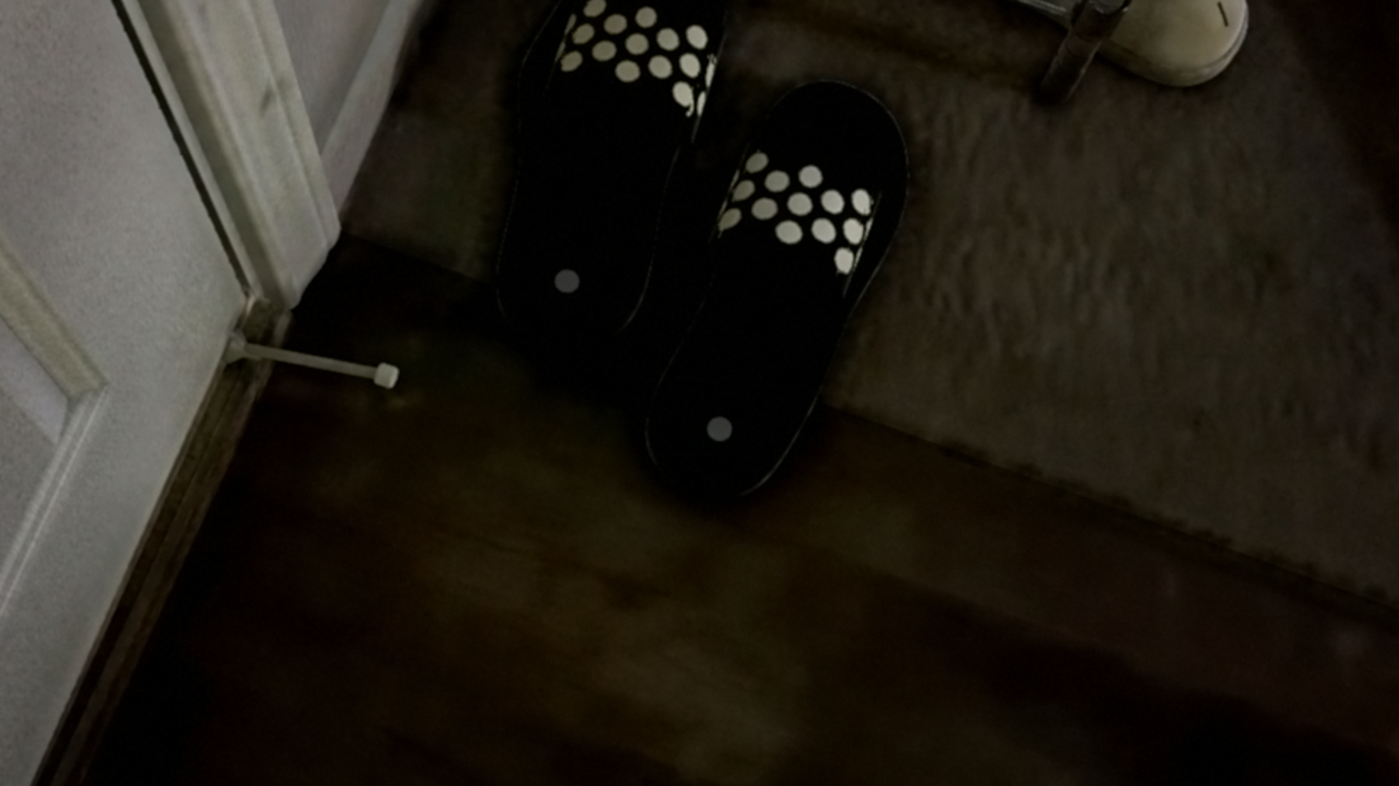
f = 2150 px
Q1. Determine whether the slide sandal at <838, 214> is wider than 0.19 metres. (Y/N)
A1. N.

Q2. What would a ruler say the slide sandal at <838, 214> is, lengthwise, in m?
A2. Probably 0.29 metres.

